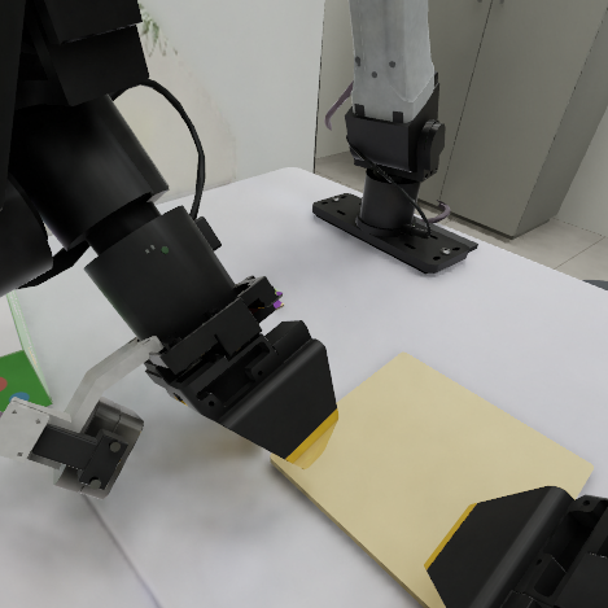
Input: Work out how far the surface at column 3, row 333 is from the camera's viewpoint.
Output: I'd estimate 27.7 centimetres.
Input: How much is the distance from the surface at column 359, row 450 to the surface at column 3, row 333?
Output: Best guess: 25.1 centimetres.
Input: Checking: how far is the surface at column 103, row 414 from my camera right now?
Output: I'd estimate 18.3 centimetres.
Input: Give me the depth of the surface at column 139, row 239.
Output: 18.3 centimetres, roughly.
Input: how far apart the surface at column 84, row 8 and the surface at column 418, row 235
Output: Straight line: 39.7 centimetres.
